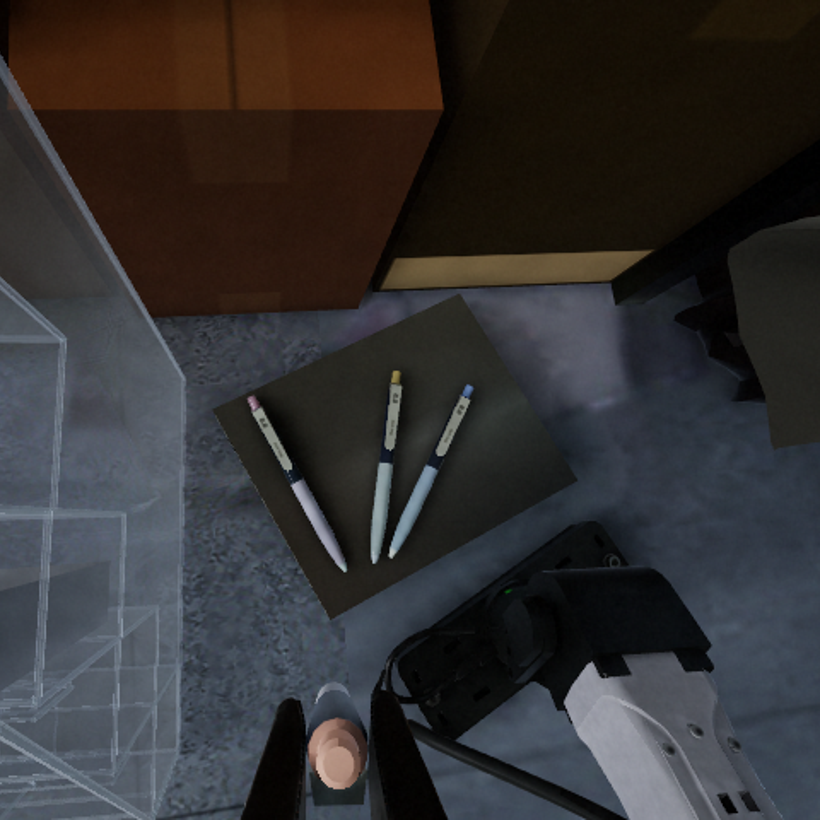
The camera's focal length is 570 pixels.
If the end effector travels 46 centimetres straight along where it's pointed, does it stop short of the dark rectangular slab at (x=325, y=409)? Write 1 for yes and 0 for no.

0

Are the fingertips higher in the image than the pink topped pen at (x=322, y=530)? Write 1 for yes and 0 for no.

0.

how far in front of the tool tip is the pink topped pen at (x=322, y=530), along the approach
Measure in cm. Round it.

Looking down the gripper's axis, the fingertips are behind the pink topped pen at (x=322, y=530) by 26 centimetres.

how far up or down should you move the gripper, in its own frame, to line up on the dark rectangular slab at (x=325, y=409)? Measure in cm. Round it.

The TCP, moving up or down in the gripper's frame to center on the dark rectangular slab at (x=325, y=409), needs to go 11 centimetres down.

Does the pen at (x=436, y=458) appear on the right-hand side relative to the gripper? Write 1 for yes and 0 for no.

1

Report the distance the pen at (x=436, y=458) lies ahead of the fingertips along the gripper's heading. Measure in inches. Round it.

The fingertips would draw level with the pen at (x=436, y=458) after a forward move of 12 inches.

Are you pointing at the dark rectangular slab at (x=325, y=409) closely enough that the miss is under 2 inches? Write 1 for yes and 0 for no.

0

